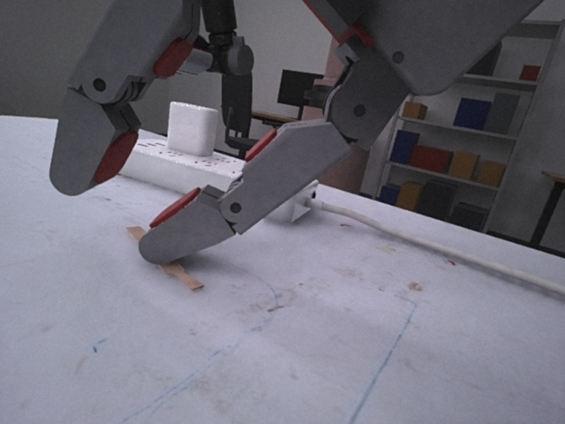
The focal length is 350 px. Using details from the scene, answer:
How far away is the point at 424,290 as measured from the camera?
0.229 meters

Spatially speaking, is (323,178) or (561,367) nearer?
(561,367)

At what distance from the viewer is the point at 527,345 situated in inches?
7.35

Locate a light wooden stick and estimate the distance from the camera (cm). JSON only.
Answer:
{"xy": [173, 268], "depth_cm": 19.0}

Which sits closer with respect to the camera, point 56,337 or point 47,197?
point 56,337

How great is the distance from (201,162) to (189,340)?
22.5 cm

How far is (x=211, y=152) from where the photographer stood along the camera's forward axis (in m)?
0.379

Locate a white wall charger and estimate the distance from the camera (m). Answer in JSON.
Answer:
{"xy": [189, 123], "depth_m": 0.360}

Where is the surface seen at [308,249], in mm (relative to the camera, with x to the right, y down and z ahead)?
(19, 28, 259)

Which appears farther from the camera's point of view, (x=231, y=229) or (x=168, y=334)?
(x=231, y=229)

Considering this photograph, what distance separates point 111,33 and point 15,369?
0.135m

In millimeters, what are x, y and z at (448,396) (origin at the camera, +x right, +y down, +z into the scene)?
(66, 73, 139)

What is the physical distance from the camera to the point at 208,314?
0.528ft

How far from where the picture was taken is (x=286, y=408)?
119mm

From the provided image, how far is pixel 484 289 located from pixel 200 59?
0.419m

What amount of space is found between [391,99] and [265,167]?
0.067 metres

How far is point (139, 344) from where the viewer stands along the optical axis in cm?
13.5

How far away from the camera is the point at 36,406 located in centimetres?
10.3

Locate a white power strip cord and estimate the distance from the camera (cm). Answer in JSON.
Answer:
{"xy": [549, 286], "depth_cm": 25.7}

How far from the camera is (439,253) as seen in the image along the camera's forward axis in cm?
30.7
